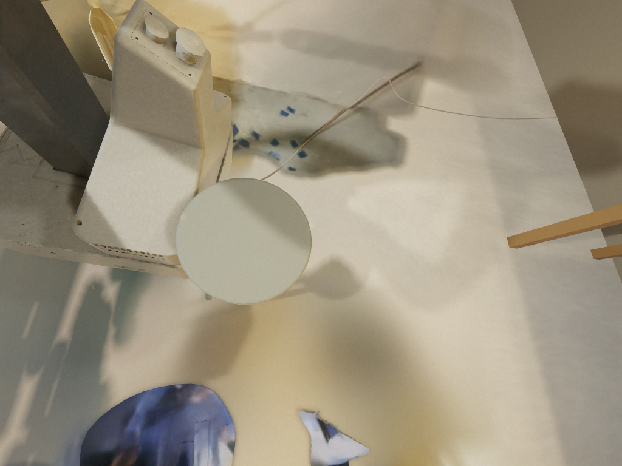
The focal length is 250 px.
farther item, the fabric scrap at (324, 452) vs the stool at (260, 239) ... the fabric scrap
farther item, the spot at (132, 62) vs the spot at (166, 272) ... the spot at (166, 272)
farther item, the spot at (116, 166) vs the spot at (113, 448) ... the spot at (113, 448)
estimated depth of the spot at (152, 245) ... 52.6 centimetres
